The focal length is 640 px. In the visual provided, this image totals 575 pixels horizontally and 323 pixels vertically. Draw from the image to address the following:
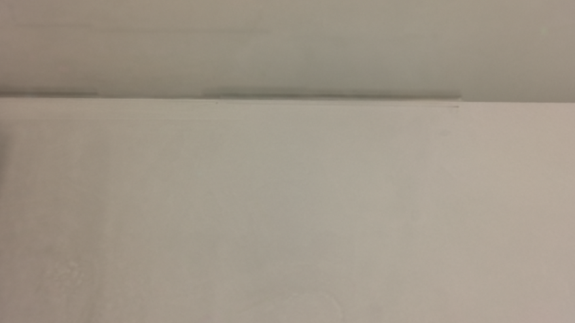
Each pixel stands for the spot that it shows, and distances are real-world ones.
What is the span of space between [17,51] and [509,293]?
39.2 centimetres

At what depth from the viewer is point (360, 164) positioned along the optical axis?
438mm

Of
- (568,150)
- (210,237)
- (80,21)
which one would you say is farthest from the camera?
(80,21)

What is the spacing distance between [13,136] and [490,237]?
0.340 meters

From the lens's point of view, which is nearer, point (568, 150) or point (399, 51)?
point (568, 150)

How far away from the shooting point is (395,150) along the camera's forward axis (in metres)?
0.449

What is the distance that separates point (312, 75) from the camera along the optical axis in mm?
496

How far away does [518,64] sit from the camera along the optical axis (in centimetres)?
47.9

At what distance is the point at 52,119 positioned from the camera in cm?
48.9

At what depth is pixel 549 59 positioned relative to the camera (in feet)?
1.559

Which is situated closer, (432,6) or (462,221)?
(462,221)

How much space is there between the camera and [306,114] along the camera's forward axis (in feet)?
1.592

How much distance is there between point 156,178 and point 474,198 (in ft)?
0.688

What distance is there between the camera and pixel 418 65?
19.08 inches

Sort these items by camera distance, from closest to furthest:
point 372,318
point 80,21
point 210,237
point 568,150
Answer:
point 372,318, point 210,237, point 568,150, point 80,21

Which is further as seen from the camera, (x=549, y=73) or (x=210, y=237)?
(x=549, y=73)

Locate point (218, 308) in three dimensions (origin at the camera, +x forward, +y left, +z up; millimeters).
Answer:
(349, 37, -80)

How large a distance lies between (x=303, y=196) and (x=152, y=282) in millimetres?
110

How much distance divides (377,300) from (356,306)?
0.041 ft

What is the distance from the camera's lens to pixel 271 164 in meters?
0.441

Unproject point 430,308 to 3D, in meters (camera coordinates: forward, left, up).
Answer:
(0.344, -0.077, -0.079)

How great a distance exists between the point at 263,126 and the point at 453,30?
0.155m

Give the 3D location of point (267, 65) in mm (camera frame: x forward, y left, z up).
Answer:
(492, 15, 73)
